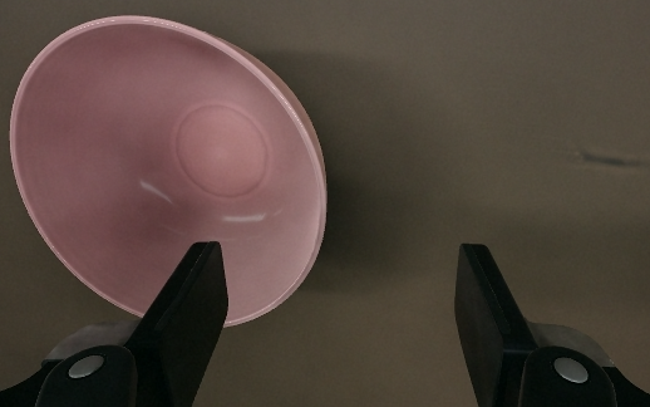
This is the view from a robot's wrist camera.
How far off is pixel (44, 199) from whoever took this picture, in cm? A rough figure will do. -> 18 centimetres
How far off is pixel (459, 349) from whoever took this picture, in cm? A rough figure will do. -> 23 centimetres
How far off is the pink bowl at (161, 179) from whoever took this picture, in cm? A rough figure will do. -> 21 centimetres
